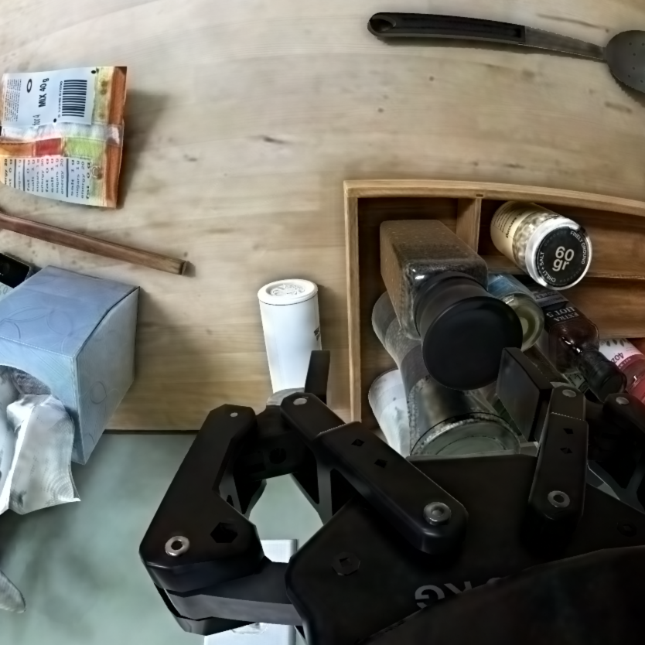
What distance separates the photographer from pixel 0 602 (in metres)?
0.194

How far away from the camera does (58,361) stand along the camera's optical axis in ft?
0.834

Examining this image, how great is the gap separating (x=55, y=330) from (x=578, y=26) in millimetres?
503

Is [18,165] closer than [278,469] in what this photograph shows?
No

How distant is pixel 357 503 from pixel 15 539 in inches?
17.03

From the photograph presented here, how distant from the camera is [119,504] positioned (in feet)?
1.167

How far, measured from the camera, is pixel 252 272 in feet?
1.206

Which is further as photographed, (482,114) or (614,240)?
(614,240)

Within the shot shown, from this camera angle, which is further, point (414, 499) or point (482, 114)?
point (482, 114)

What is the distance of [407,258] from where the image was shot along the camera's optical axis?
24.3 cm

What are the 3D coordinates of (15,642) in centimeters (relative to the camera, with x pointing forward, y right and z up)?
(20.4, -26.7, -25.4)

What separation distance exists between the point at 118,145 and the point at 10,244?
17.5cm

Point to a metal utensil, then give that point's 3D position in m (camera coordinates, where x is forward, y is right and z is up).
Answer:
[2, 592], at (0.203, -0.254, -0.196)

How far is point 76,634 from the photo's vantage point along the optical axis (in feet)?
0.735

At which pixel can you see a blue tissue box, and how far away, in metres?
(82,362), 0.272 metres

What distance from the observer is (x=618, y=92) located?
0.916 ft

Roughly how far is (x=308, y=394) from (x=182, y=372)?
1.077 ft

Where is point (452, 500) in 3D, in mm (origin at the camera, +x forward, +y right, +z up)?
(70, 25, -33)

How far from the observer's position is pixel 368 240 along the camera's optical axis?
34.6cm
